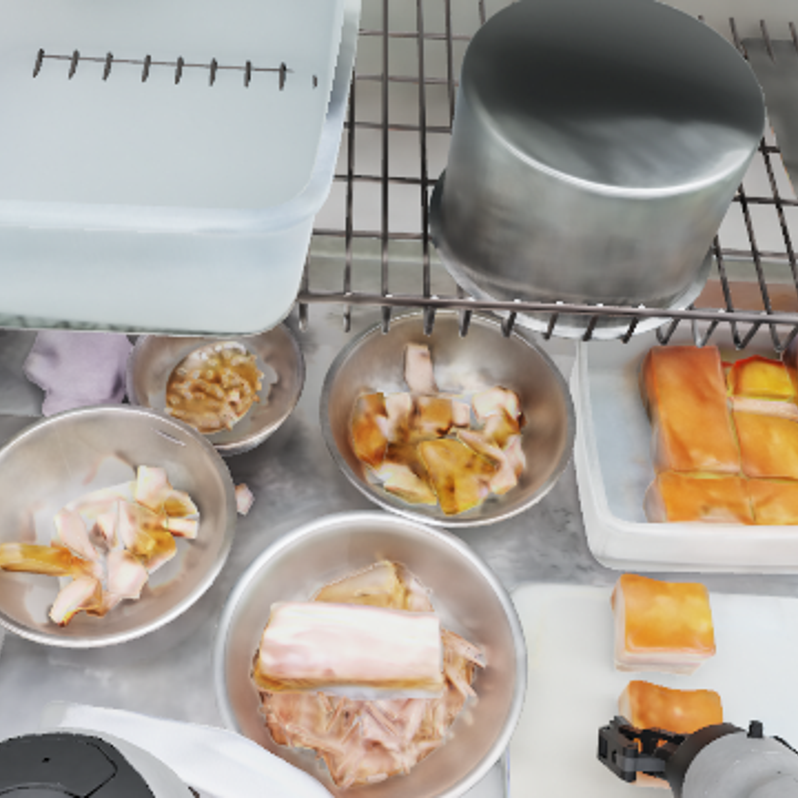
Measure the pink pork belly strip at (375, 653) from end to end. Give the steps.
Real size ≈ 15.5 cm
Opposite edges: (259, 644), (442, 659)
Apparent size = sqrt((442 - 259)^2 + (659 - 644)^2) = 184 px
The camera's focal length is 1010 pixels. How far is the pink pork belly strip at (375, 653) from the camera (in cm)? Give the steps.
Distance from the camera = focal length * real size / apparent size = 1010 * 15.5 / 184 = 85.1 cm
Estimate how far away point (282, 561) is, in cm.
90.7
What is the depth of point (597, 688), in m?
0.91
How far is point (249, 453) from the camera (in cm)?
104.4
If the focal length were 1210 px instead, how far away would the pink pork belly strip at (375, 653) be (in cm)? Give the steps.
Distance from the camera = focal length * real size / apparent size = 1210 * 15.5 / 184 = 101.9 cm
